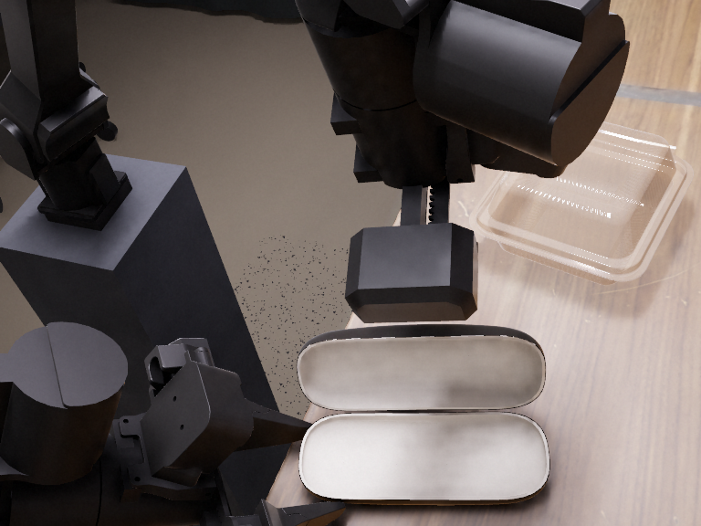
Operator: Find out if the spot at <319, 361> is farther than 30 cm from the camera
[1] Yes [2] No
Robot: [1]
Operator: Quick one: depth of the spot at <642, 22>?
[1] 137.4 cm [2] 52.6 cm [3] 85.0 cm
Robot: [3]
Operator: Is the glasses case at <363, 459> more distant from the camera than 31 cm?
[1] Yes [2] No
Robot: [1]
